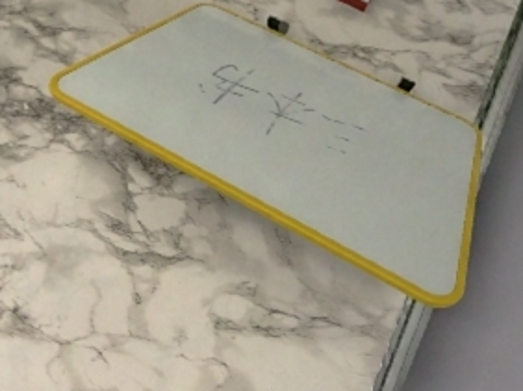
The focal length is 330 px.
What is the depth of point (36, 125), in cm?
37.4
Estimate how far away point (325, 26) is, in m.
0.348
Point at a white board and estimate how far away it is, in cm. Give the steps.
Position in the image: (338, 162)
Edge pixels: (128, 37), (470, 225)
Span in the image = √((470 − 128)² + (225 − 37)²) = 390 px
True span ≈ 29.8 cm
Distance from the camera = focal length × true span / span in the image = 330 × 29.8 / 390 = 25.2 cm
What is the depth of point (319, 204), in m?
0.206
